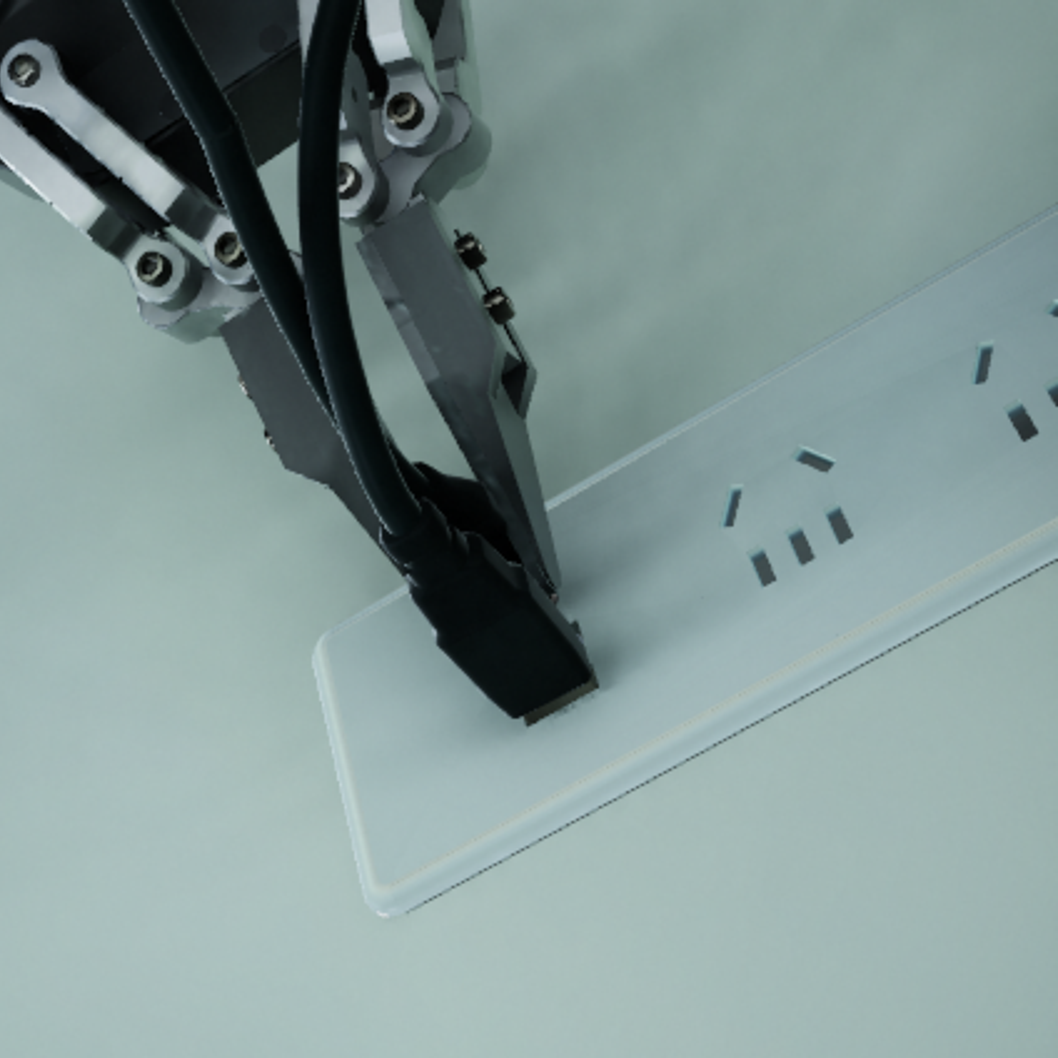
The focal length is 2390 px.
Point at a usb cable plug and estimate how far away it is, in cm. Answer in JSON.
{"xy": [482, 592], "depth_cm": 33.4}
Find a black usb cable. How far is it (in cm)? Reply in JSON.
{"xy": [325, 313], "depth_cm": 31.3}
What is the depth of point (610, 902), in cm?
33.5
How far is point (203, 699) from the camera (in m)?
0.41
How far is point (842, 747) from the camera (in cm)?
32.8
